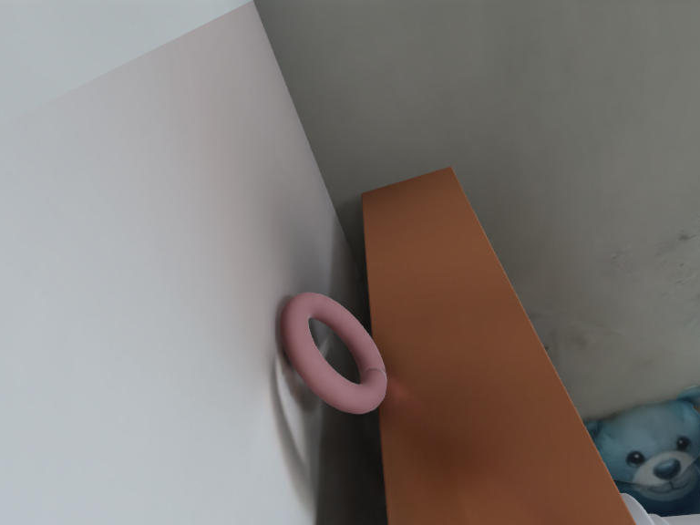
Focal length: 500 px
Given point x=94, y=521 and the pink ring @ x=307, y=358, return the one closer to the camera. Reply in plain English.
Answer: Point x=94, y=521 sits closer.
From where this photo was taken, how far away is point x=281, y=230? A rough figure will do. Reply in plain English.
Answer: Estimated at 0.25 m.
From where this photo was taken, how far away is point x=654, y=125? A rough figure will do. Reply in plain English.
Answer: Somewhere near 0.43 m.
